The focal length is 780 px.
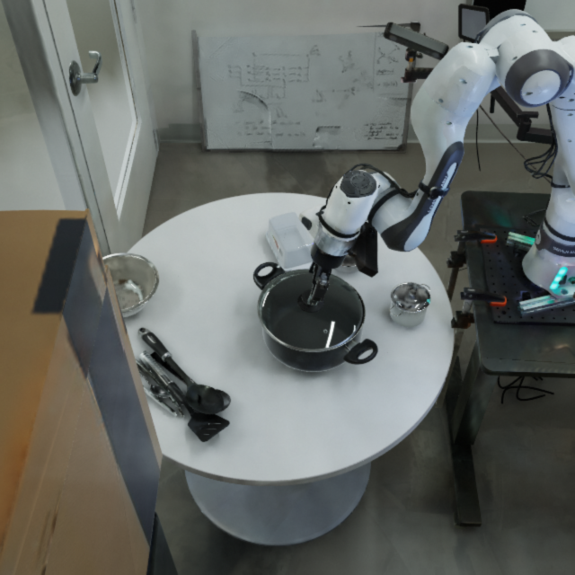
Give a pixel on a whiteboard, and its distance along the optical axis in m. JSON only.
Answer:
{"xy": [301, 73], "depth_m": 3.259}

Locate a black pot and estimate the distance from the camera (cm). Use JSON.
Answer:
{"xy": [329, 358], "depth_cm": 180.2}

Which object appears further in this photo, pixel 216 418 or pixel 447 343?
pixel 447 343

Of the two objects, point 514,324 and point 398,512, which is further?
point 398,512

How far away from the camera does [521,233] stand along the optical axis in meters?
2.009

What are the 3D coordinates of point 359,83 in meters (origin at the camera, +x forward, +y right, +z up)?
(3.283, 0.303, 0.857)

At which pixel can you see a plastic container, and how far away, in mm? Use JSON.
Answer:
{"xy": [292, 252], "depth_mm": 2022}

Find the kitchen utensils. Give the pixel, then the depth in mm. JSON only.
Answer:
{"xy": [198, 420], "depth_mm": 1761}

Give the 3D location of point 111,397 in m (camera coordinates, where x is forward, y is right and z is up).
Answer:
(1.119, -0.251, -0.157)

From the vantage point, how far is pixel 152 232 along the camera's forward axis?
7.145 ft

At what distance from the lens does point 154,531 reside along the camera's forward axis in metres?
1.423

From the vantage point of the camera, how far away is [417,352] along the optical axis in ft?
6.235

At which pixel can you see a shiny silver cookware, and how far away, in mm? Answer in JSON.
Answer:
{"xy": [407, 295], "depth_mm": 1919}

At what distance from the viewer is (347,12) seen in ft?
10.072

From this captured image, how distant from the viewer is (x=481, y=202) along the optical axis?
209.3 centimetres

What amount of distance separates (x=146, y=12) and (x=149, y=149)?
552 mm

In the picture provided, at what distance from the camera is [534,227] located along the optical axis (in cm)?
204.2

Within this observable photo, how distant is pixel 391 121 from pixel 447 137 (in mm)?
1995

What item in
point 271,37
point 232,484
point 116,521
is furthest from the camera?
point 271,37

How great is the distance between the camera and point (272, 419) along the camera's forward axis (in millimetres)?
1782

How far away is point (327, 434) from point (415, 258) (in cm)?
59.4

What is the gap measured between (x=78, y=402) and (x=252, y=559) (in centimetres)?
153.1
